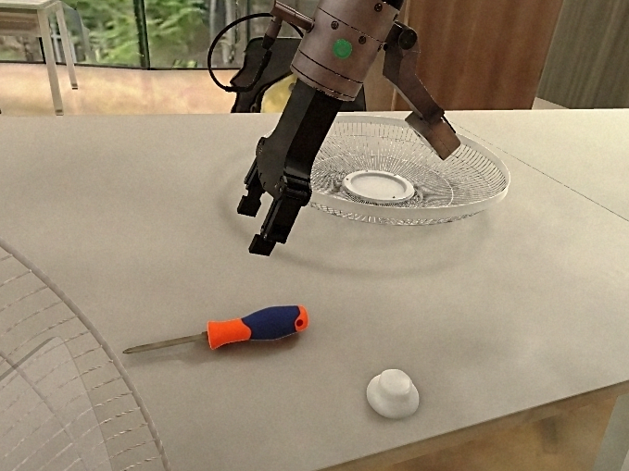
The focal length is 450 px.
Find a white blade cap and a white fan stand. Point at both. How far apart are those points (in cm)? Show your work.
White blade cap: at (400, 395), depth ≈ 41.7 cm
White fan stand: at (43, 278), depth ≈ 21.3 cm
Difference in the image plane ≈ 24.0 cm
Depth difference = 41.7 − 21.3 = 20.4 cm
Straight-line distance = √(difference in the image plane² + depth difference²) = √(24.0² + 20.4²) = 31.5 cm
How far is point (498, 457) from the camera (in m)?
1.224
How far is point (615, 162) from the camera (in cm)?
112.3
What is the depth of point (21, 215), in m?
0.670
